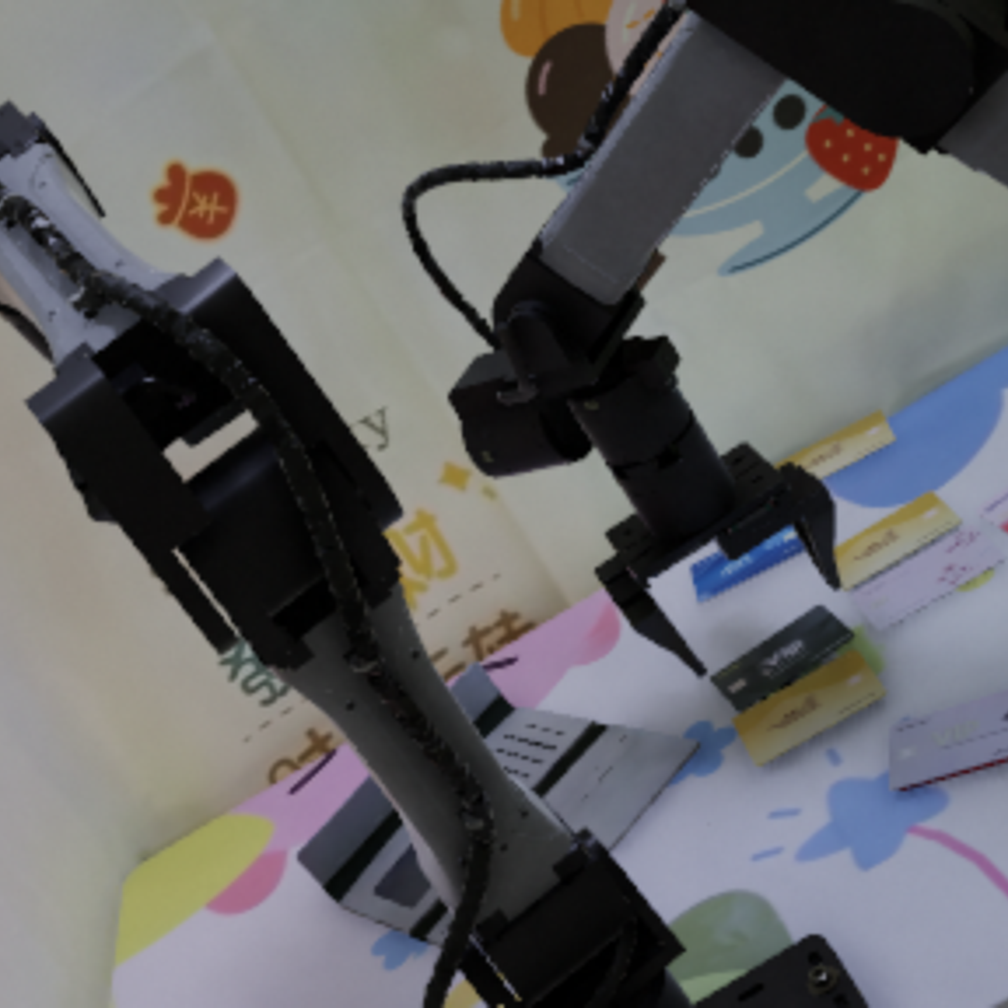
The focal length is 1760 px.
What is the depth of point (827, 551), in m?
1.026
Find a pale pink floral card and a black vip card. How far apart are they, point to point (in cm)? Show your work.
Pale pink floral card: at (946, 575), depth ≈ 107.0 cm
Black vip card: at (750, 677), depth ≈ 110.4 cm
Offset in the image plane ≈ 12.9 cm
Depth offset = 110.4 − 107.0 = 3.4 cm
Total distance = √(offset in the image plane² + depth offset²) = √(12.9² + 3.4²) = 13.3 cm
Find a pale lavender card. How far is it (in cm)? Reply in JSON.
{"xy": [992, 715], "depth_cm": 94.0}
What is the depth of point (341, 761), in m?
1.333
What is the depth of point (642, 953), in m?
0.812
